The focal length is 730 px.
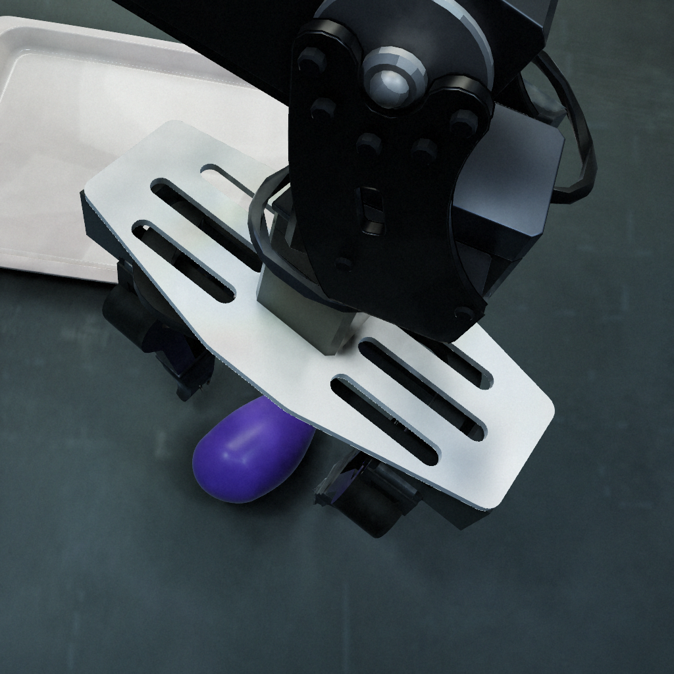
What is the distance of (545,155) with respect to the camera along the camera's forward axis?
0.475 feet

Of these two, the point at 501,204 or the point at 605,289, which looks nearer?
the point at 501,204

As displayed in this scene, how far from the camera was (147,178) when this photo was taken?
8.62 inches

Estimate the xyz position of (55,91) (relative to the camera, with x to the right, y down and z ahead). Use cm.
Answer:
(-14.6, -12.8, 37.9)

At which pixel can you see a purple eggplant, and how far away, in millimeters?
[243,461], 279 millimeters

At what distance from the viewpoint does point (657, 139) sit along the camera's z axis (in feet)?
1.47

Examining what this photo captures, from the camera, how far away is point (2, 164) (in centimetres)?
35.5

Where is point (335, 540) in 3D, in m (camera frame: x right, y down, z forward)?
(-0.001, 0.087, 0.310)

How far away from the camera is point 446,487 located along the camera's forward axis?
0.20m

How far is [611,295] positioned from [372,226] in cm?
29.9

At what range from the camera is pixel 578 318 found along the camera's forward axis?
1.252 ft

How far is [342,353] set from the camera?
0.21 m

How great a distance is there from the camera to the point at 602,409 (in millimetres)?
361

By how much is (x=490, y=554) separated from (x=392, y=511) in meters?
0.11

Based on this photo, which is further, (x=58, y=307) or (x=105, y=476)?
(x=58, y=307)

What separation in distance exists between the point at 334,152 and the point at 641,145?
0.39m

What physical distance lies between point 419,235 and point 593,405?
26.8 cm

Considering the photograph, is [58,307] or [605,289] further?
[605,289]
